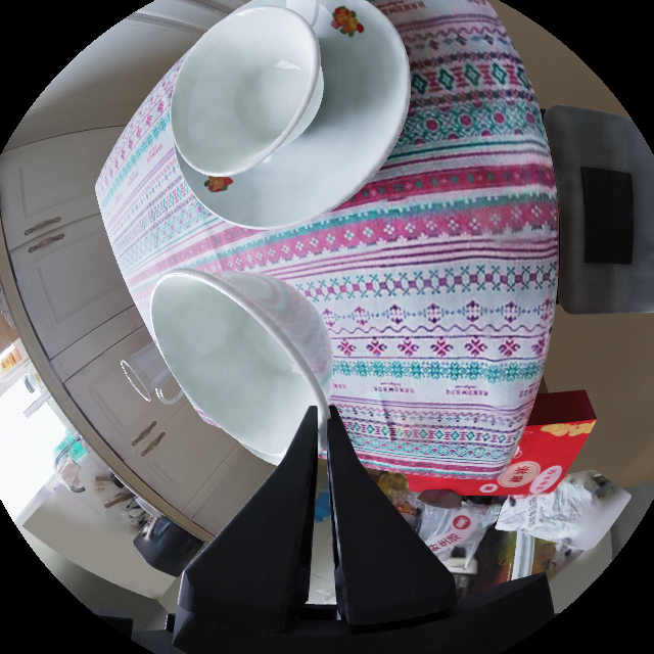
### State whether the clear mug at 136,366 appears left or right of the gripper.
left

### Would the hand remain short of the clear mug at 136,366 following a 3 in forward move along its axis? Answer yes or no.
yes

